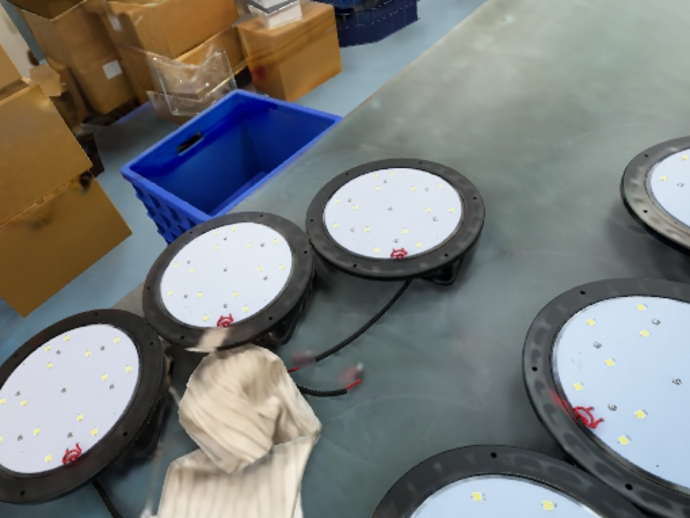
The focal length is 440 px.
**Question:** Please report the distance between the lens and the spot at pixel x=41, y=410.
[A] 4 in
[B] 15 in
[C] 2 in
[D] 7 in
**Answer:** [B]

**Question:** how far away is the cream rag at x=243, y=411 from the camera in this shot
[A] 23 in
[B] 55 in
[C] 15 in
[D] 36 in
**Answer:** [C]

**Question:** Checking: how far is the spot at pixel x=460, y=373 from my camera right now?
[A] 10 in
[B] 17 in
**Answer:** [B]

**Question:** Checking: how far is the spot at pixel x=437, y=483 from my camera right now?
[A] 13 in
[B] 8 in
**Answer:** [A]

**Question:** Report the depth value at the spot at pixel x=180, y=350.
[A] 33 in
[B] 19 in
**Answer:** [B]

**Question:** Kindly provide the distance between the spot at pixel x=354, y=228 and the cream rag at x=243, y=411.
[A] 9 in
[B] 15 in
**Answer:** [A]

